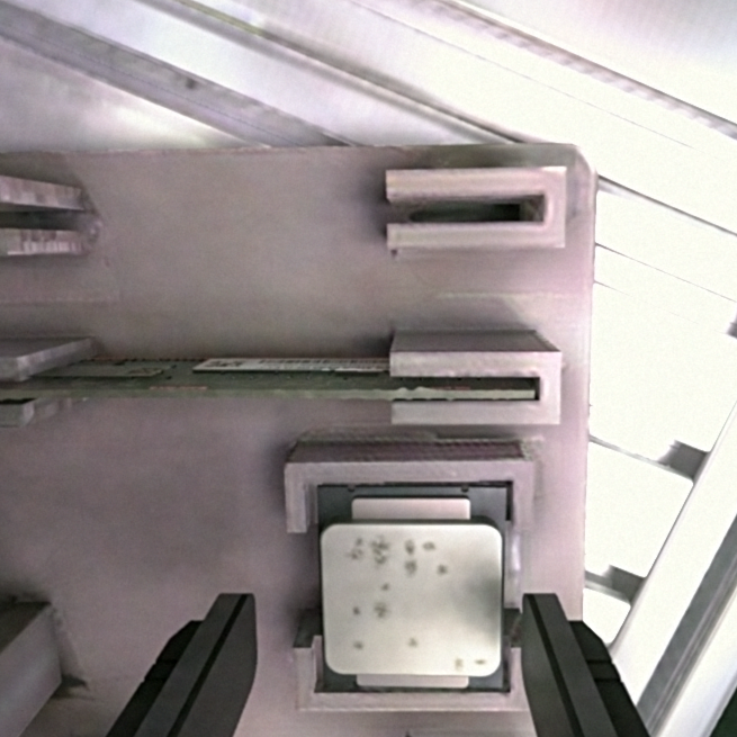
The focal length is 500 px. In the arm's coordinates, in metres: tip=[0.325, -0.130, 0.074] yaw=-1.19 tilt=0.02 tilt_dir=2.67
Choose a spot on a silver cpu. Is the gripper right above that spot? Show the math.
Silver cpu: pixel (447, 559)
Where the gripper would land: (390, 611)
Error right in the image ≈ 0.013 m
Error up in the image ≈ 0.013 m
Image right, in the arm's axes = (cos(yaw), sin(yaw)) = (cos(-1.19), sin(-1.19)) = (0.372, -0.928)
Image up, in the arm's axes = (-sin(yaw), cos(yaw)) = (0.928, 0.372)
Move = error right * image right + error up * image up = 0.013 * (0.372, -0.928) + 0.013 * (0.928, 0.372) = (0.017, -0.007) m
Target = tip + move = (0.325, -0.130) + (0.017, -0.007) = (0.342, -0.137) m
Length of the move = sqrt(0.017^2 + (-0.007)^2) = 0.018 m
Lined up (within 0.02 m)? 0.018 < 0.02, so yes
